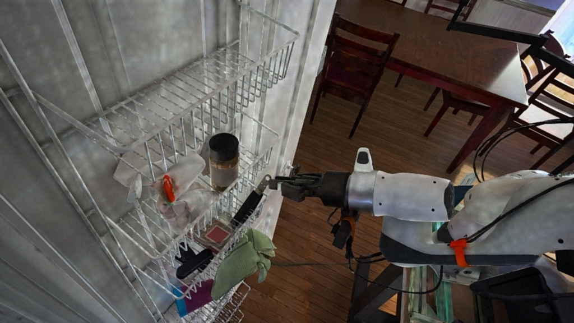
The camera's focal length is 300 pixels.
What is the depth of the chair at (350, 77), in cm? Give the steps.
Actual span ~ 41.0 cm
Edge pixels: (322, 69), (376, 86)
Span in the image = sqrt((376 - 322)**2 + (86 - 69)**2) = 57 px
Distance from the camera = focal length * actual span / span in the image = 300 * 41.0 / 57 = 215.8 cm
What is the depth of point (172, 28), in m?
0.37
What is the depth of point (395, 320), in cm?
151.8
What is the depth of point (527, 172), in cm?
74.5
